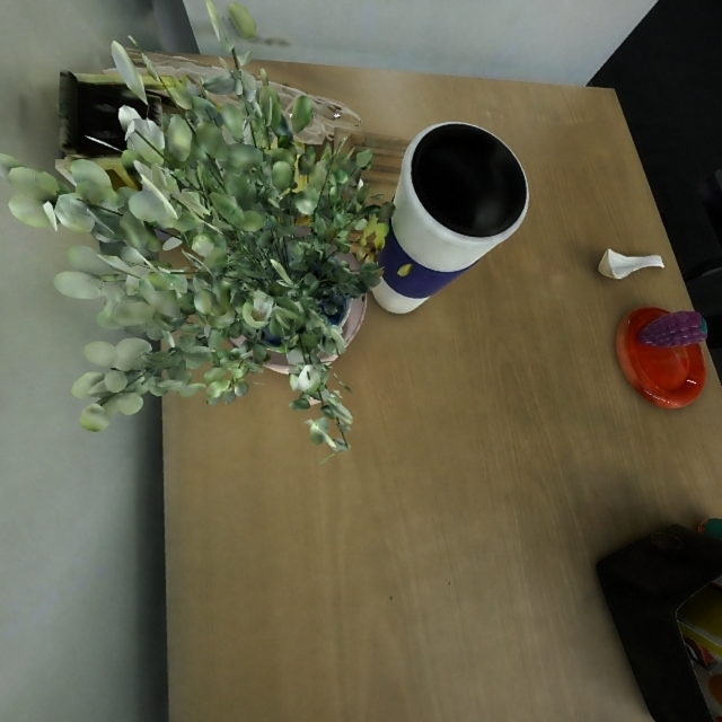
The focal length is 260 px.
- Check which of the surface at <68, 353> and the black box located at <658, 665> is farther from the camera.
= black box located at <658, 665>
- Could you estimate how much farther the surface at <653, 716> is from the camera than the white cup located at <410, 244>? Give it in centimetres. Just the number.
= 8.8
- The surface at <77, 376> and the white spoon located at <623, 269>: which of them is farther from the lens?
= white spoon located at <623, 269>
